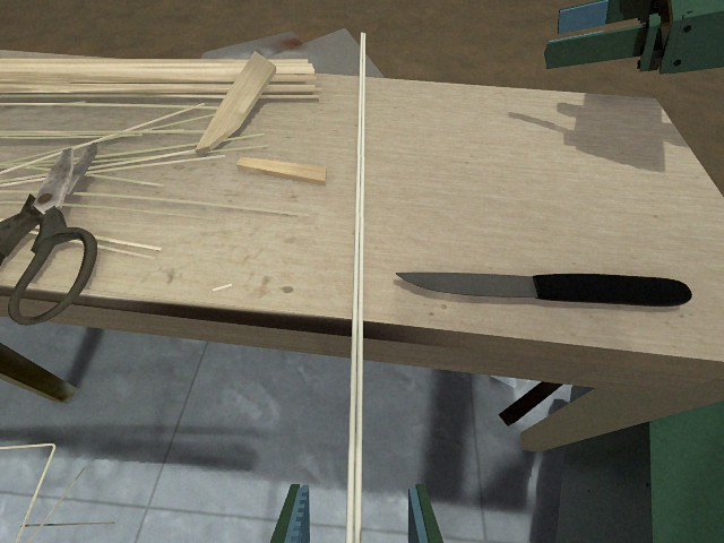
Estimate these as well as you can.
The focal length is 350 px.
Q: Distance from camera to the surface at (x=524, y=171) minus distance to the black handled knife at (x=615, y=285): what is it in inches? Round it.
A: 4 in
Q: Which lies at a shorter distance from the camera: the surface at (x=589, y=339) or the pale wooden sticks at (x=17, y=70)?
A: The surface at (x=589, y=339)
Q: distance camera the broad wooden strip at (x=246, y=86)
Use inches. Round it.
A: 15 in
Q: Determine the additional camera distance of the surface at (x=113, y=147) over the surface at (x=207, y=267). Use inches. Round it.
A: 3 in
Q: I'm wondering how far the black handled shears at (x=51, y=232) is from the surface at (x=113, y=147). Use inches. Round it.
A: 5 in
Q: the black handled shears at (x=51, y=232) vs the thin pale wooden stick at (x=351, y=434), which is further away
A: The black handled shears
Q: distance camera the surface at (x=406, y=213)
Use inches. Round it.
A: 12 in
Q: Length of the straight line joining the black handled knife at (x=615, y=285) and the thin pale wooden stick at (x=351, y=434) in inches? Round it.
A: 8 in
